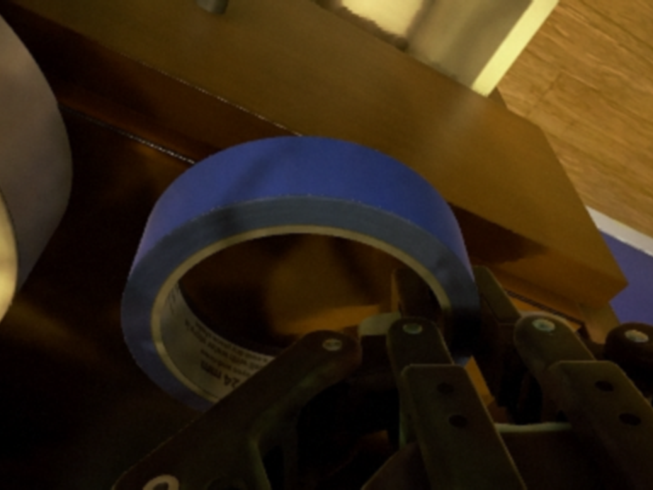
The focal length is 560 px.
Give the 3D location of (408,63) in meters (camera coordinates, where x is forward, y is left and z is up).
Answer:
(0.260, -0.038, 0.084)

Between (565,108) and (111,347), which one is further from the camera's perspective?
(565,108)

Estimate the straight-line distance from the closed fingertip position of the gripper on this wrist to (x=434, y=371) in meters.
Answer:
0.07

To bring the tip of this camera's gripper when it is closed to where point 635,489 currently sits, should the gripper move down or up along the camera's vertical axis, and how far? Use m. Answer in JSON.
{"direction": "down", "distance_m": 0.017}

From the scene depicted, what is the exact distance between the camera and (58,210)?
6.18 inches

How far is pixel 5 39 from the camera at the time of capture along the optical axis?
0.13 meters

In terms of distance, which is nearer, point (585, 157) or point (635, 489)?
point (635, 489)

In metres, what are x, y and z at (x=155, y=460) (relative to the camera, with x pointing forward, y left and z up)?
(0.085, 0.026, -0.032)

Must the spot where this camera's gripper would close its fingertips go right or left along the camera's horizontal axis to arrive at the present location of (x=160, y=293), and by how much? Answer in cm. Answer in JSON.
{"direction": "left", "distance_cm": 7.4}

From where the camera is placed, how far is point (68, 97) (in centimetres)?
15.1

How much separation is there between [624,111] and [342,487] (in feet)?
4.42

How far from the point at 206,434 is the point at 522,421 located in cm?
7.4

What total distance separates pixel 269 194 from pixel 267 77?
0.07 m

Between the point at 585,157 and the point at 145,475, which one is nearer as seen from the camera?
the point at 145,475

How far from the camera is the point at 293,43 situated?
8.28 inches

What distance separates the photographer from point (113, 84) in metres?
0.15

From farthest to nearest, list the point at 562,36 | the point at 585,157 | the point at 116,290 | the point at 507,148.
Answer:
the point at 585,157 → the point at 562,36 → the point at 507,148 → the point at 116,290

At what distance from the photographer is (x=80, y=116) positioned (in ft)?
0.49

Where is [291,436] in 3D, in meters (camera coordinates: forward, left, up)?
(0.103, 0.006, -0.035)

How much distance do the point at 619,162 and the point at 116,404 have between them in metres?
1.49

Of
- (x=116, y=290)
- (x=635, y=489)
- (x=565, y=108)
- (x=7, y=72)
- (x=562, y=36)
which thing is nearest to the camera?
(x=635, y=489)

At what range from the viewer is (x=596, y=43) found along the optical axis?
4.022 feet

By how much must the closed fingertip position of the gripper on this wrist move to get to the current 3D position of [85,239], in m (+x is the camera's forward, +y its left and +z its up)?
(0.006, 0.108, 0.017)

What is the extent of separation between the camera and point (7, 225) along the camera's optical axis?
127 millimetres

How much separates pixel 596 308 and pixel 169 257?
0.16 metres

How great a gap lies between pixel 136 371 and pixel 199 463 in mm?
145

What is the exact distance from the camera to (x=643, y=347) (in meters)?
0.11
